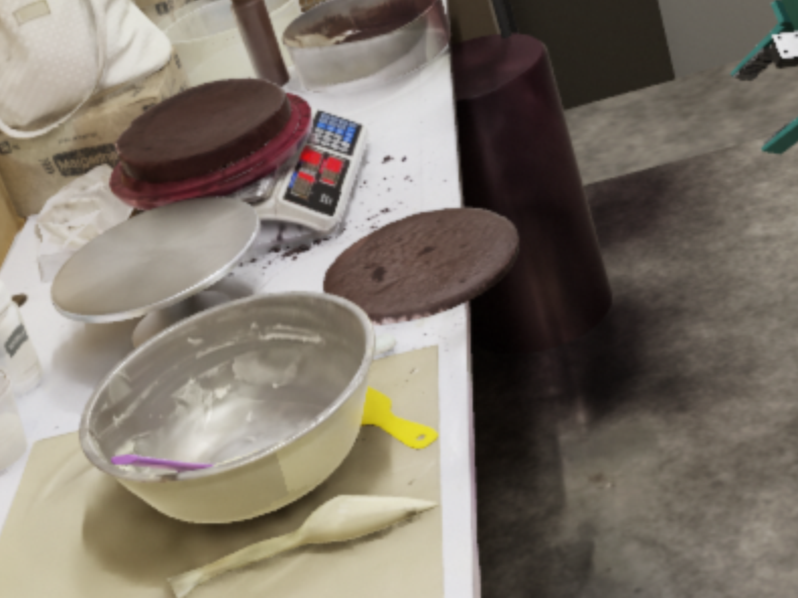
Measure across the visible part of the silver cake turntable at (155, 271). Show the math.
True size ≈ 28.9 cm
Endpoints: (65, 316), (258, 220)
Size in pixels = sqrt((258 - 65)^2 + (316 - 220)^2) = 216 px
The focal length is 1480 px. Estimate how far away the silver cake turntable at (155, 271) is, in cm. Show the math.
Depth = focal length * true size / size in pixels = 1480 * 28.9 / 216 = 198.0 cm
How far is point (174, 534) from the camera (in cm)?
165.5
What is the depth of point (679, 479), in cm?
270.9
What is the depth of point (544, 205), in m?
3.070
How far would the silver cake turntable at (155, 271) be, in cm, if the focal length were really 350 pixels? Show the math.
Depth = focal length * true size / size in pixels = 350 * 28.9 / 216 = 46.8 cm
